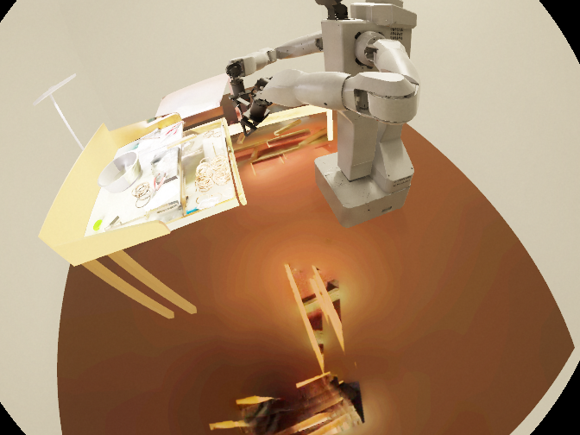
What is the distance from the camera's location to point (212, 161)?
3.059ft

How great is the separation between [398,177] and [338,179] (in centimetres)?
37.0

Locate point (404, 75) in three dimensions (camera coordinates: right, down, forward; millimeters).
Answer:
(284, -342, 444)

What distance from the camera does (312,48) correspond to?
989 mm

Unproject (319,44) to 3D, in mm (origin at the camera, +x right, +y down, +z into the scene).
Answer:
(168, -897, 967)

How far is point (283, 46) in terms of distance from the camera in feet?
3.44

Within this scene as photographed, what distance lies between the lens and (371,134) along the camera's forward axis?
110.6cm

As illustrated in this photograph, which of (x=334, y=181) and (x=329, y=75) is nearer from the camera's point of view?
(x=329, y=75)

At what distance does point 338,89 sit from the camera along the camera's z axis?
0.49 meters

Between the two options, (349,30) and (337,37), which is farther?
(337,37)

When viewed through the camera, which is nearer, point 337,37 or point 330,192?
point 337,37

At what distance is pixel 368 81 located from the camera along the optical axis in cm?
43.2

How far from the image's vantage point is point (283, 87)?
0.58m

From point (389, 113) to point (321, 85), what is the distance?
7.49 inches

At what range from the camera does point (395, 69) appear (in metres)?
0.47

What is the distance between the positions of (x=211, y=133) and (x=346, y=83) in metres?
0.92

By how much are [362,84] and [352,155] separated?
76.2 centimetres
